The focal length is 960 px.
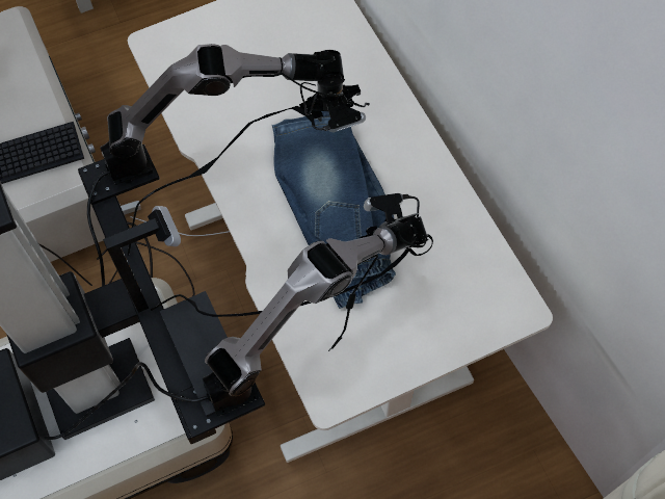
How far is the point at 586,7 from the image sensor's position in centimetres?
167.8

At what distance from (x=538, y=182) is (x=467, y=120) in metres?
0.30

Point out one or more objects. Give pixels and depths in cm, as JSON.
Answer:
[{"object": "keyboard", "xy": [47, 156], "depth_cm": 278.0}]

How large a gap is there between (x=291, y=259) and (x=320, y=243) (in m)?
0.44

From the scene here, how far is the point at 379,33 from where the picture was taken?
8.663ft

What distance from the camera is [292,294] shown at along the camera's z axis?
179.3 centimetres

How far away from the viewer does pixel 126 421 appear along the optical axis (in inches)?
96.44

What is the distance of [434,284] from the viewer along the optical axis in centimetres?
225.4

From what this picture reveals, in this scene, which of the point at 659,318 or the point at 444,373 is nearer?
the point at 659,318

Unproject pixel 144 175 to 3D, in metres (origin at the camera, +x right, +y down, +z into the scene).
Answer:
(-0.441, -0.175, 2.267)

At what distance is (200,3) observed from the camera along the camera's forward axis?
356.4 centimetres

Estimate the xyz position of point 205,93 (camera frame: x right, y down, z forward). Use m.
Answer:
(-0.265, -0.325, 2.005)

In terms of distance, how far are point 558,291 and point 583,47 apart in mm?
761

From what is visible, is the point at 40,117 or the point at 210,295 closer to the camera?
the point at 40,117

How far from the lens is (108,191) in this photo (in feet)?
7.38

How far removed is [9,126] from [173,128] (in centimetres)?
68.1

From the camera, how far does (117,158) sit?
218.1 cm

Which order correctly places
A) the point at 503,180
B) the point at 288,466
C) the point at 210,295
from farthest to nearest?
the point at 210,295, the point at 288,466, the point at 503,180
